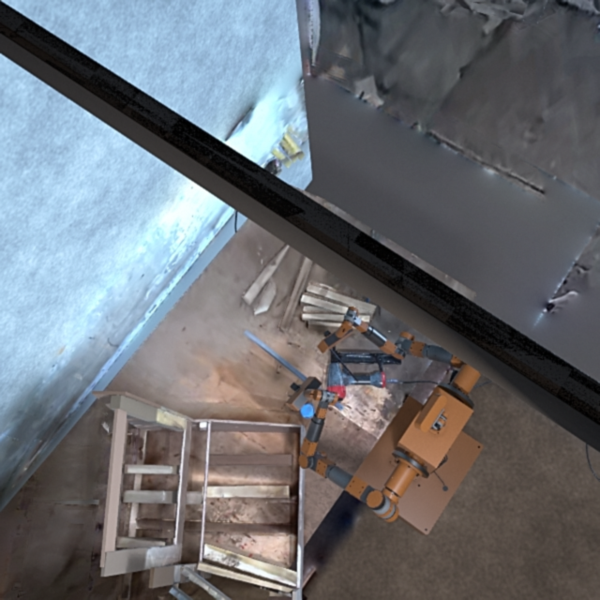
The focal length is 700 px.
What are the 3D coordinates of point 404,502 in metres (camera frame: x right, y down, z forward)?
(0.548, 1.063, 3.652)

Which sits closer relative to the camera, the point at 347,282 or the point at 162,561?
the point at 347,282

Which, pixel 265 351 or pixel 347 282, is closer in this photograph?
pixel 347 282

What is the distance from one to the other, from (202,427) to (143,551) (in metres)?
0.621

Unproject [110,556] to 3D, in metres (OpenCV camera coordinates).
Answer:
(-0.645, 0.871, 2.369)

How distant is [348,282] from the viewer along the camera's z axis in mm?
1293

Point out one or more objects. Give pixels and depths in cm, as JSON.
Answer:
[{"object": "long wooden stick", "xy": [288, 311], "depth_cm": 347.7}, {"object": "light wood wedge", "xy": [266, 276], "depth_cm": 354.6}, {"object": "brown wooden board", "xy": [276, 461], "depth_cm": 323.3}, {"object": "light wooden slat", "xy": [262, 492], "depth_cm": 319.0}]

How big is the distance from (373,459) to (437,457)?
111.3 cm

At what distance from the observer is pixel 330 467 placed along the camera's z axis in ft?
9.337

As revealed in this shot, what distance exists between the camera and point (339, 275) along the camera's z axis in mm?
1288

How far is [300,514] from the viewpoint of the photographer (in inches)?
118.12

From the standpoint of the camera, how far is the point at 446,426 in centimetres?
269.5

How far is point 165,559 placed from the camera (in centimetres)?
274.3

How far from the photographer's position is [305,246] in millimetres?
1278

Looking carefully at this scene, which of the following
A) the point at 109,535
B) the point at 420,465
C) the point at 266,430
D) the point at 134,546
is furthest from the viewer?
the point at 266,430

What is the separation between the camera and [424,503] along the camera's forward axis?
11.957 ft

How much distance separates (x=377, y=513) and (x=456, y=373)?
0.660m

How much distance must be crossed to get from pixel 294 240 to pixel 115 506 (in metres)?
1.558
